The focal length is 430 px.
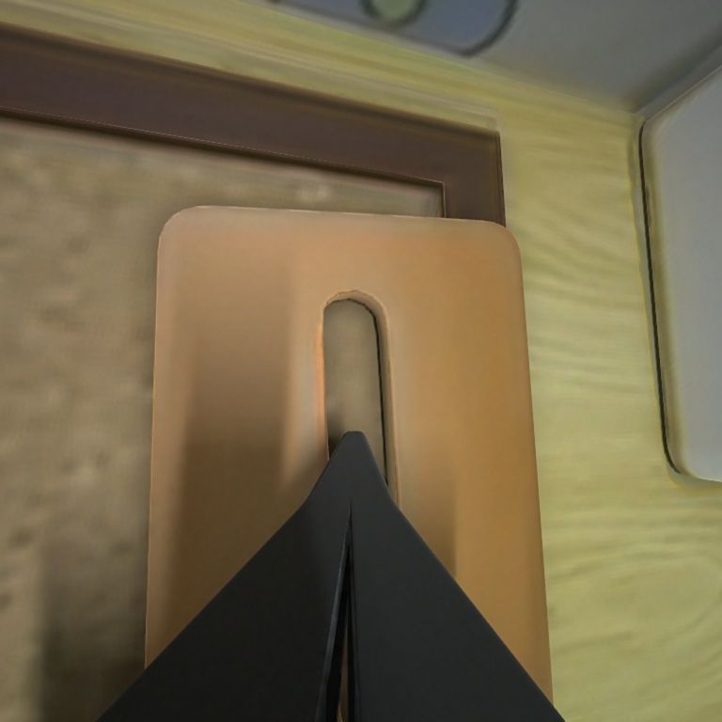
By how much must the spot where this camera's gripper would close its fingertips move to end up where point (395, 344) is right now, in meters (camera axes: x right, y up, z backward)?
(0.012, 0.028, -0.022)

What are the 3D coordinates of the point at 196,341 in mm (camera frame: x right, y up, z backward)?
(-45, 5, -117)

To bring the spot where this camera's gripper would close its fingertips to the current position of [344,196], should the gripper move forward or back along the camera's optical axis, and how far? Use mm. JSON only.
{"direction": "forward", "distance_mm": 36}

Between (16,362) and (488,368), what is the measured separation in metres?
0.13

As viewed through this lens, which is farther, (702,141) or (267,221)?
(702,141)

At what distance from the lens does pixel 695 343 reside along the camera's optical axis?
0.18m

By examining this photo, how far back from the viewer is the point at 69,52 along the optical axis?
12.0 cm

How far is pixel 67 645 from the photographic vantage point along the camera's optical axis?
0.351 feet

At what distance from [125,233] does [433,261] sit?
9.2 cm

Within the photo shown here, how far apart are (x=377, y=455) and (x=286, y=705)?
100mm

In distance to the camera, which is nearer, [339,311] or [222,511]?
[222,511]

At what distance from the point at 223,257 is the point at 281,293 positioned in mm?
19

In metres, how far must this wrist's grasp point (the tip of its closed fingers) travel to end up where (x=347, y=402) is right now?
0.03

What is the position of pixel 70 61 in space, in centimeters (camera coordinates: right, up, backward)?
(-8.1, 8.3, -12.0)

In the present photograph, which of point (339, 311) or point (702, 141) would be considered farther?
point (702, 141)

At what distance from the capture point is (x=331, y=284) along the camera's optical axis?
0.13 m

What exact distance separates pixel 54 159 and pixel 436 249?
0.371 ft

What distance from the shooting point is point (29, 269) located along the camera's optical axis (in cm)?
11.5

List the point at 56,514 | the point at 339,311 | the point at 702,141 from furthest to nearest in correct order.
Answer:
the point at 702,141 → the point at 339,311 → the point at 56,514

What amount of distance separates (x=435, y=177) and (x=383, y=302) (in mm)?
55

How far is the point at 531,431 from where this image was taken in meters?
0.14

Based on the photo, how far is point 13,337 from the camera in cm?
11.2

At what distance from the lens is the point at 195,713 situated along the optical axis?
0.125ft

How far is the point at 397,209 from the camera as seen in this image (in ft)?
0.50

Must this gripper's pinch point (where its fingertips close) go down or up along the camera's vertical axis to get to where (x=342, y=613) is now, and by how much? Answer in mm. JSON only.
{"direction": "down", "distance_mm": 28}

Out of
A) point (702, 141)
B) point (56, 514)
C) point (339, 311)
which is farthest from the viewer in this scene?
point (702, 141)

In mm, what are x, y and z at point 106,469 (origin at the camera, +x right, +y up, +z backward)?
(-67, -29, -114)
